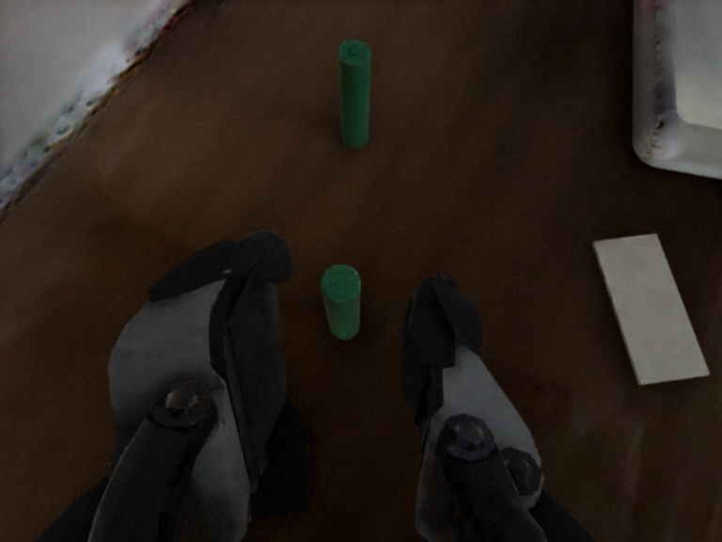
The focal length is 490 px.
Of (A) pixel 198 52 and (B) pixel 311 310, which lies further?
(A) pixel 198 52

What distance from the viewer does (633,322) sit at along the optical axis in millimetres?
165

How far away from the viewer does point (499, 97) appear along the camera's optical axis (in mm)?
200

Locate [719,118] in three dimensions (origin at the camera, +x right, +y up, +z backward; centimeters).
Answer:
(12.5, 5.3, -17.1)

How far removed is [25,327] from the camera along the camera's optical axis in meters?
0.165

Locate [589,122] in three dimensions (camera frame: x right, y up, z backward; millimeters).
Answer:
(91, 59, -196)

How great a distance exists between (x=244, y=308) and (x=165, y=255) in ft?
0.314

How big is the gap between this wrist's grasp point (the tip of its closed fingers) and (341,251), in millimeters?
46

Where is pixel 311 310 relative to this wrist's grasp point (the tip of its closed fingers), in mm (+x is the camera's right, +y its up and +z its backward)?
(-14, -7, -36)

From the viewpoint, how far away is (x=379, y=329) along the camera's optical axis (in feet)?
0.544

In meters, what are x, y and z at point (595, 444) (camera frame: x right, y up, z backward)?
(0.073, -0.054, -0.153)

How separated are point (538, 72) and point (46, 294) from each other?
0.205 metres

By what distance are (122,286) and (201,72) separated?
0.094 metres

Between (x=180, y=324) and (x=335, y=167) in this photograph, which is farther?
(x=335, y=167)

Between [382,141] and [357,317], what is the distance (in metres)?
0.079

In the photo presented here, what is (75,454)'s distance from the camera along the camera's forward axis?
15.1 centimetres

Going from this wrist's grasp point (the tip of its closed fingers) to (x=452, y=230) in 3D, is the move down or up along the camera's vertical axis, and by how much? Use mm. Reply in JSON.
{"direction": "up", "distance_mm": 22}

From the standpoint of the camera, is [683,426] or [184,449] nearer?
[184,449]

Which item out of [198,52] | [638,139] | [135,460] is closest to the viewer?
[135,460]

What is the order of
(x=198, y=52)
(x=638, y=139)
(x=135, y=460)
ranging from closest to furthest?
(x=135, y=460), (x=638, y=139), (x=198, y=52)

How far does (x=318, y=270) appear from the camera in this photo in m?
0.173

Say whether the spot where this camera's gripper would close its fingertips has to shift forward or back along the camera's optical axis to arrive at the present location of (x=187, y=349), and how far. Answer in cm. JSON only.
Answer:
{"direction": "back", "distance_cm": 4.9}

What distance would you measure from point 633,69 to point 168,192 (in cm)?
19.2

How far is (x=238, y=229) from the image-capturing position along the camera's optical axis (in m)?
0.178

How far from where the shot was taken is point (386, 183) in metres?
0.185

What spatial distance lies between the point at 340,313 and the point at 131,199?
101mm

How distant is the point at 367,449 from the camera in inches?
6.00
